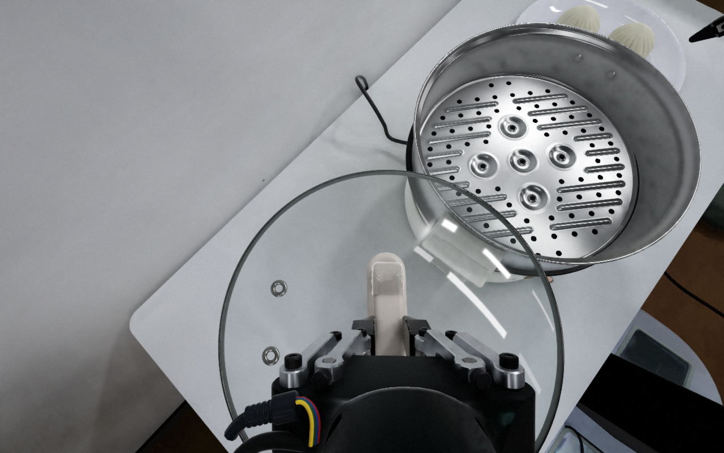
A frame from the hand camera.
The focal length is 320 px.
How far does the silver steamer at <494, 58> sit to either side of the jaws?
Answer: right by 14.9 centimeters
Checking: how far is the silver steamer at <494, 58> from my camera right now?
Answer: 42.9 centimeters
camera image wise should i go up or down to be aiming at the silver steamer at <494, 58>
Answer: up
